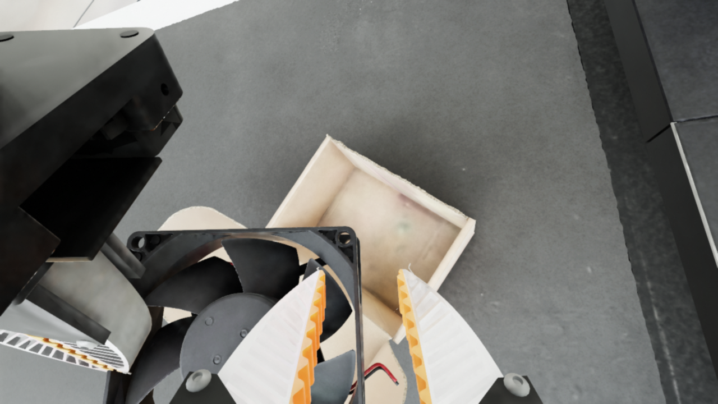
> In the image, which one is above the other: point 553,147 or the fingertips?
Point 553,147.
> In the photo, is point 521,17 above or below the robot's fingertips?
Above.
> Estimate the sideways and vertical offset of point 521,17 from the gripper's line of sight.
19.3 centimeters right, 11.7 centimeters up.
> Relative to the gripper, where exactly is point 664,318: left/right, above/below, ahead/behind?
27.0 centimeters right, 14.1 centimeters down, 12.8 centimeters forward.
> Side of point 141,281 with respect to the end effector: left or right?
Left.
